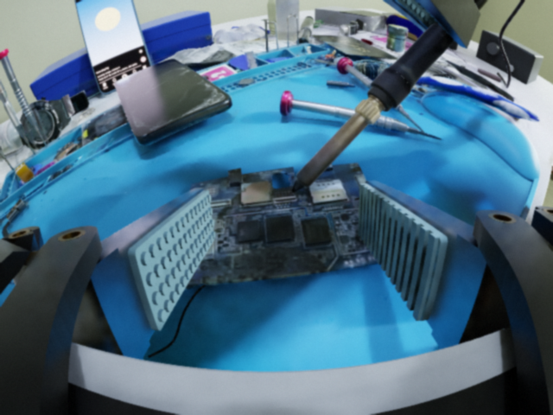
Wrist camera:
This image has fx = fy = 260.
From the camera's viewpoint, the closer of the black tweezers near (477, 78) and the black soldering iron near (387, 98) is the black soldering iron.
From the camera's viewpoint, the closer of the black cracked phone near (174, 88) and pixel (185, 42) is the black cracked phone near (174, 88).
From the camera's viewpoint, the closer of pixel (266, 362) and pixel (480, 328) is pixel (480, 328).
